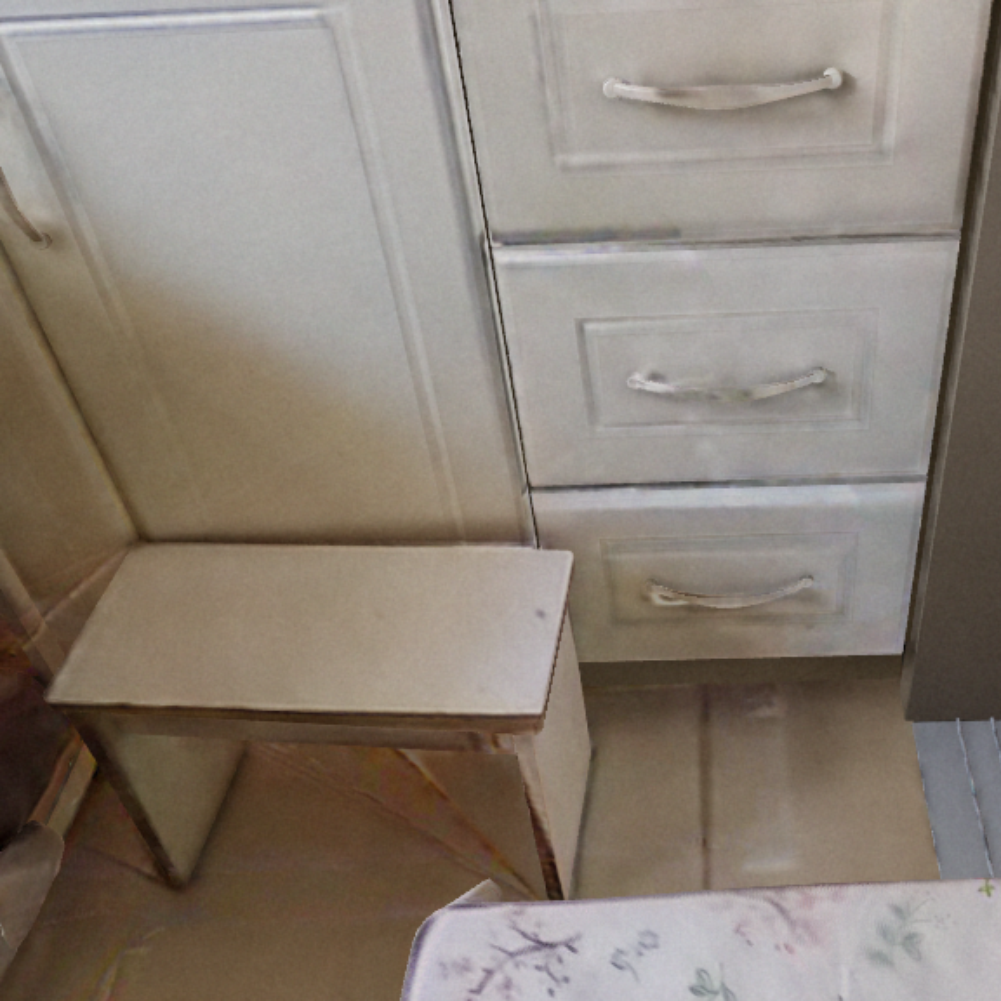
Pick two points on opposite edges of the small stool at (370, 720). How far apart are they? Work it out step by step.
Actual size ≈ 39.4 cm
Endpoints: (68, 714), (587, 725)
Size in pixels = √((587 - 68)² + (725 - 714)²) = 519 px
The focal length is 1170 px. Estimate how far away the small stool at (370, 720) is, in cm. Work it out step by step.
Distance from the camera = focal length × actual size / size in pixels = 1170 × 39.4 / 519 = 88.8 cm
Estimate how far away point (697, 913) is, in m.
0.519
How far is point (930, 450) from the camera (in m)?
0.903
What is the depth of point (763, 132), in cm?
72.5
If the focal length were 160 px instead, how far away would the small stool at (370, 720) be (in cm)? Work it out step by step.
Distance from the camera = focal length × actual size / size in pixels = 160 × 39.4 / 519 = 12.1 cm
